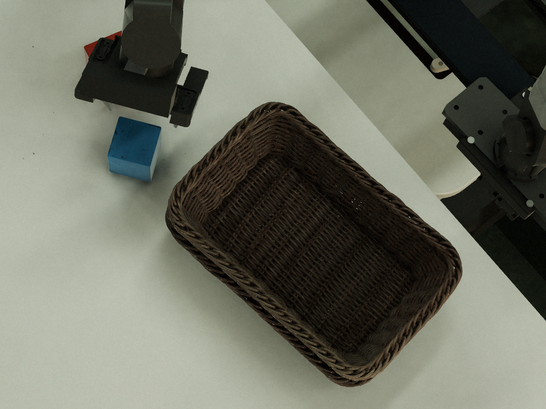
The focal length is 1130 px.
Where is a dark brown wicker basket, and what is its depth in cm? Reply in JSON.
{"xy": [190, 226], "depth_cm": 120.7}
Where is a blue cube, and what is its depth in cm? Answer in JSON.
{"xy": [135, 157], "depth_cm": 127.9}
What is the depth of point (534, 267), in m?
2.141
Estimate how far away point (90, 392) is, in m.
1.251
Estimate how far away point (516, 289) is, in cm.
133.0
